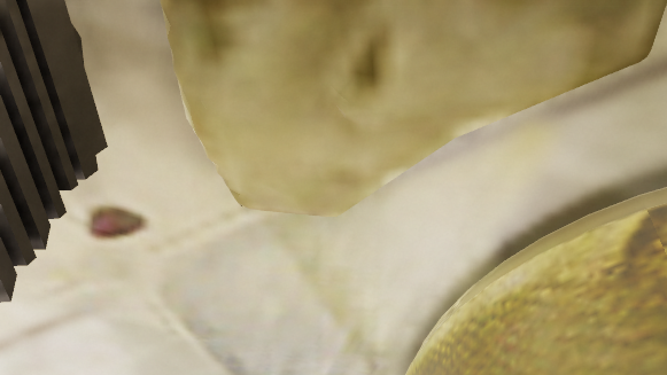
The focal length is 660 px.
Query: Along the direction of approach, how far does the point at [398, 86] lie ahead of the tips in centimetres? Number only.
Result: 1.0
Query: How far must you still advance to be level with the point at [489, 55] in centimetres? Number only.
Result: 1.0
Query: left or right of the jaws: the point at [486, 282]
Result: right
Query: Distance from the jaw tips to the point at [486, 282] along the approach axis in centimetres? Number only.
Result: 1.4
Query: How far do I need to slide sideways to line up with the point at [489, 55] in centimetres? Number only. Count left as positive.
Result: -1.2
